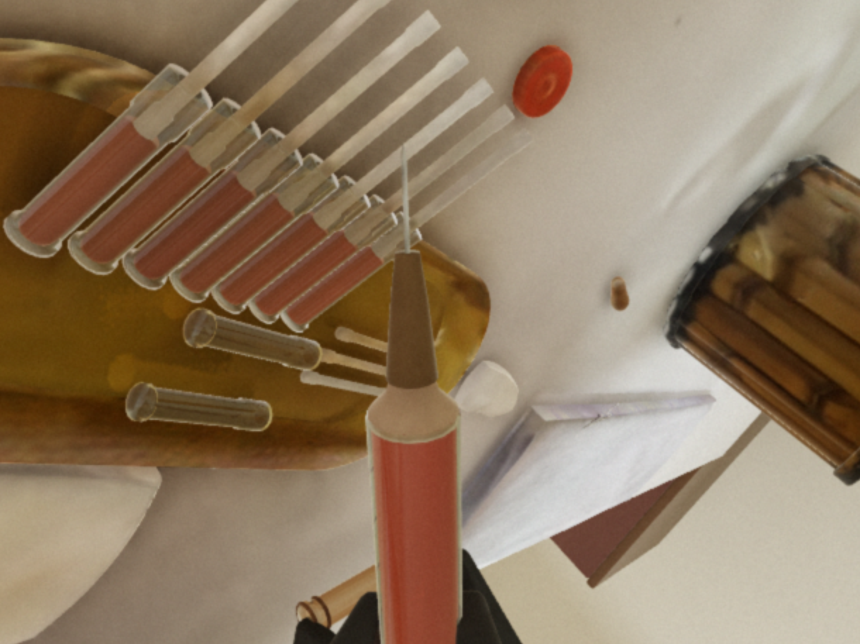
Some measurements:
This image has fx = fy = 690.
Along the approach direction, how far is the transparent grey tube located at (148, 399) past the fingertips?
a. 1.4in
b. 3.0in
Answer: b. 3.0in
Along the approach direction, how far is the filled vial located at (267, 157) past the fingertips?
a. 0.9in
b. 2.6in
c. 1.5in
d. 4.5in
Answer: b. 2.6in
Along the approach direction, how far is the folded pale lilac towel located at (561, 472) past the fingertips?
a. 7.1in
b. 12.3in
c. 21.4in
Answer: b. 12.3in
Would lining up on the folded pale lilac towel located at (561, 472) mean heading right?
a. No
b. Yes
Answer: b. Yes
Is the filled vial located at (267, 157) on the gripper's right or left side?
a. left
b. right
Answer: a. left
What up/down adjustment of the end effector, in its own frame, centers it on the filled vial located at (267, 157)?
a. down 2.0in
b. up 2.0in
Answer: b. up 2.0in
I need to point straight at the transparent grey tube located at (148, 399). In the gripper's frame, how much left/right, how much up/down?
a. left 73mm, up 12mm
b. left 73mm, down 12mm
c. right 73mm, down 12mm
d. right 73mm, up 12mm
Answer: b. left 73mm, down 12mm
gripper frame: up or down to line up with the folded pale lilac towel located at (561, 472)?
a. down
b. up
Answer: a. down
